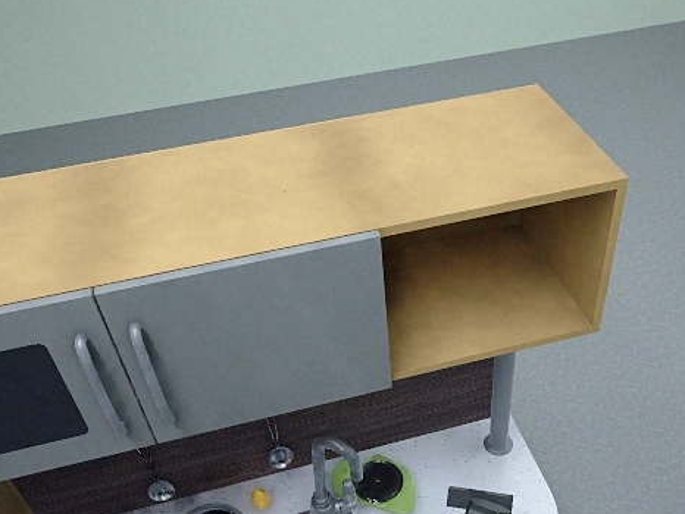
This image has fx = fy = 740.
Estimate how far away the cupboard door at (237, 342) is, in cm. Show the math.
Physical size ≈ 28.2 cm
Opposite edges: (125, 365), (386, 312)
Size in the image = sqrt((386 - 125)^2 + (365 - 312)^2) = 266 px
Depth = focal length * physical size / size in the image = 740 * 28.2 / 266 = 78.5 cm
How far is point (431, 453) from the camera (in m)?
1.36
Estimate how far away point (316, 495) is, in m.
1.20
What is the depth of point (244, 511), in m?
1.29
